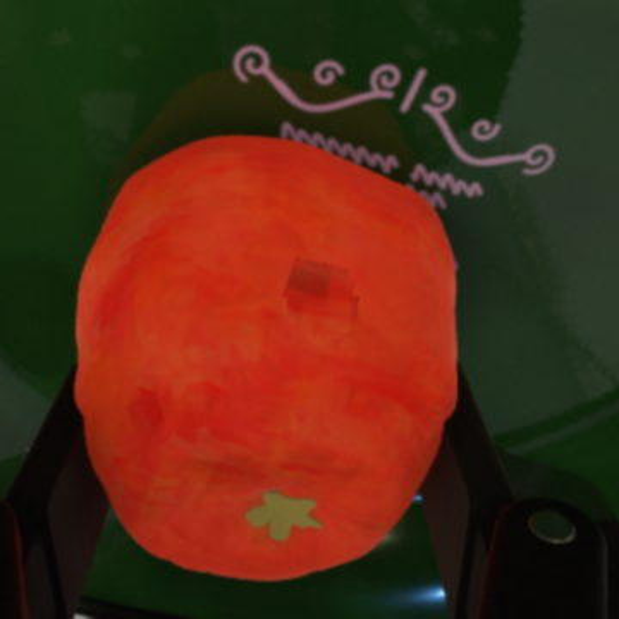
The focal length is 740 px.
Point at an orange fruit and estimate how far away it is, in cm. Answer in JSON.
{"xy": [198, 408], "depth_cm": 9.2}
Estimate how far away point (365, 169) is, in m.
0.123
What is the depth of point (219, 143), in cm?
11.6
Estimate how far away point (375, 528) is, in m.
0.106
